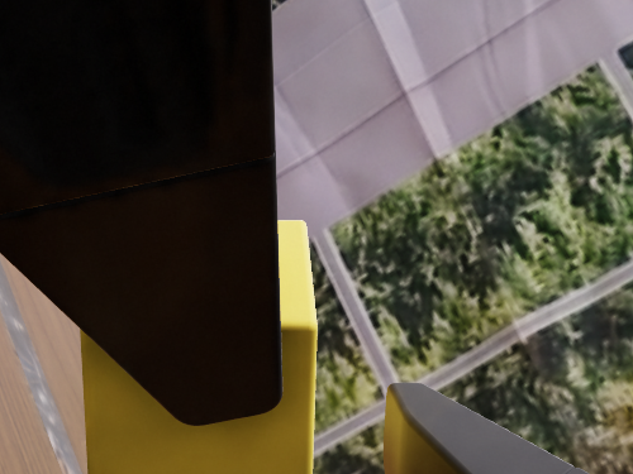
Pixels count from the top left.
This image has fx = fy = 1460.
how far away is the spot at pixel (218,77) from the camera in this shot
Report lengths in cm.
The estimated depth of the spot at pixel (218,77) from the camera is 12.1 cm.

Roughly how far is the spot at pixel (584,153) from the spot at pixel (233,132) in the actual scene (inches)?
The distance of the spot at pixel (584,153) from the spot at pixel (233,132) is about 29.3 in.

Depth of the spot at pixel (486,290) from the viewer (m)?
Along the camera's viewing axis, the spot at pixel (486,290) is 0.852 m out.

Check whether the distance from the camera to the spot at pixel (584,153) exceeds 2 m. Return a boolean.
false

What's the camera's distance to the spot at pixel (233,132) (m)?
The distance from the camera to the spot at pixel (233,132) is 0.125 m.

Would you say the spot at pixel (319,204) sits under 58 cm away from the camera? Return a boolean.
false

